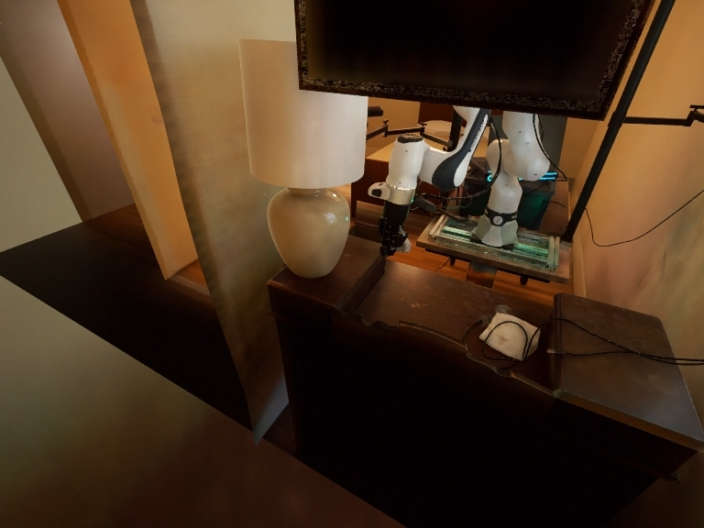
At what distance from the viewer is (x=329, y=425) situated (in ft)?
4.060

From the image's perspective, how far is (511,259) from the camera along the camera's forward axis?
132.1cm

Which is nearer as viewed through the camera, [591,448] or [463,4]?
[463,4]

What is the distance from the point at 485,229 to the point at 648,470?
880 millimetres

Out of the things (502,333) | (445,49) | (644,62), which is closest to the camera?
(445,49)

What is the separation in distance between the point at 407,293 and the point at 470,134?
0.524 meters

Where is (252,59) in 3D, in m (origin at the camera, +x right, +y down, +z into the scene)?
(-0.193, -0.398, 0.640)

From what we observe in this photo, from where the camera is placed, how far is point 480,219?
1.366m

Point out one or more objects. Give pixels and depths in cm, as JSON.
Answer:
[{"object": "folded cloth", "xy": [509, 340], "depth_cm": 92.0}, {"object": "lamp", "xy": [329, 151], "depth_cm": 71.4}]

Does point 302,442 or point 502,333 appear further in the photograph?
point 302,442

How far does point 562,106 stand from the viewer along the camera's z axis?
16.69 inches

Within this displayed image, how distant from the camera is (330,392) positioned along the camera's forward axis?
1.116 m

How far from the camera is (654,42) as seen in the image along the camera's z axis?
103.1 centimetres

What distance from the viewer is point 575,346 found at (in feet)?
2.523

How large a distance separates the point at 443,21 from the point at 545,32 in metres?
0.128

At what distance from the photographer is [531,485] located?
869 millimetres

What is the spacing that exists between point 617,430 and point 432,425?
43.4 cm

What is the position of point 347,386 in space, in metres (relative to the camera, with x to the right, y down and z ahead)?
(-0.013, 0.389, 1.047)
